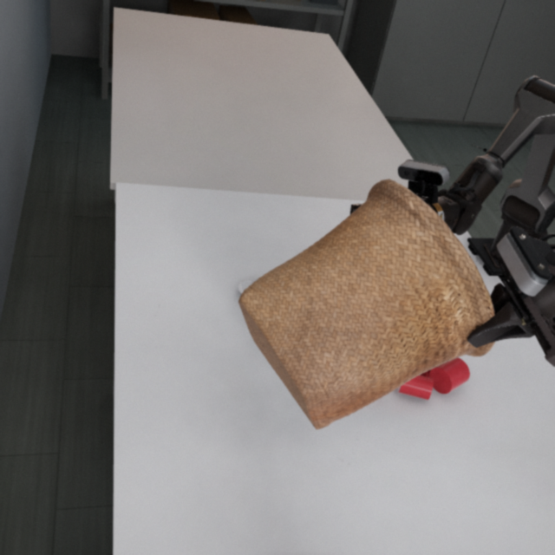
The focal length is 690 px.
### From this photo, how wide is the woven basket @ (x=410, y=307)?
27.1 centimeters

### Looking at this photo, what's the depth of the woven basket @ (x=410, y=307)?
77.9 centimeters

